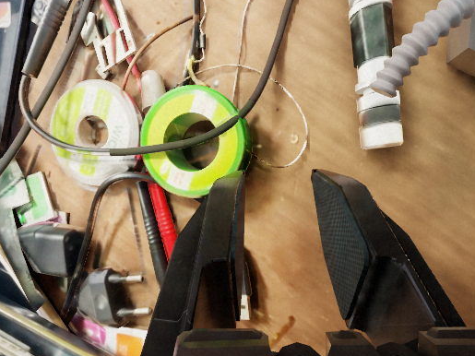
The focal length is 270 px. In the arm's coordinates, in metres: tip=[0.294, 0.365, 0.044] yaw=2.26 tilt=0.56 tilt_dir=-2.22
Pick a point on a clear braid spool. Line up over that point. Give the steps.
Clear braid spool: at (100, 98)
Going straight down, the gripper lands at: (281, 171)
Error right in the picture ≈ -0.090 m
Error up in the picture ≈ 0.040 m
Picture right, in the arm's axes = (cos(yaw), sin(yaw)) = (cos(2.26), sin(2.26)) = (-0.636, 0.772)
Picture up, in the arm's axes = (-sin(yaw), cos(yaw)) = (-0.772, -0.636)
Move = error right × picture right + error up × picture up = -0.090 × (-0.636, 0.772) + 0.040 × (-0.772, -0.636) = (0.026, -0.095) m
Goal = tip + move = (0.294, 0.365) + (0.026, -0.095) = (0.320, 0.270) m
Distance to move = √(0.026² + (-0.095)²) = 0.098 m
Lined up before the move (within 0.02 m)? 0.098 ≥ 0.02, so no
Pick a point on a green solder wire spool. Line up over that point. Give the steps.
Green solder wire spool: at (173, 166)
Going straight down, the gripper lands at: (281, 171)
Error right in the picture ≈ -0.048 m
Error up in the picture ≈ 0.005 m
Picture right, in the arm's axes = (cos(yaw), sin(yaw)) = (cos(2.26), sin(2.26)) = (-0.636, 0.772)
Picture up, in the arm's axes = (-sin(yaw), cos(yaw)) = (-0.772, -0.636)
Move = error right × picture right + error up × picture up = -0.048 × (-0.636, 0.772) + 0.005 × (-0.772, -0.636) = (0.027, -0.040) m
Goal = tip + move = (0.294, 0.365) + (0.027, -0.040) = (0.321, 0.325) m
Distance to move = √(0.027² + (-0.040)²) = 0.048 m
Lined up before the move (within 0.02 m)? 0.048 ≥ 0.02, so no
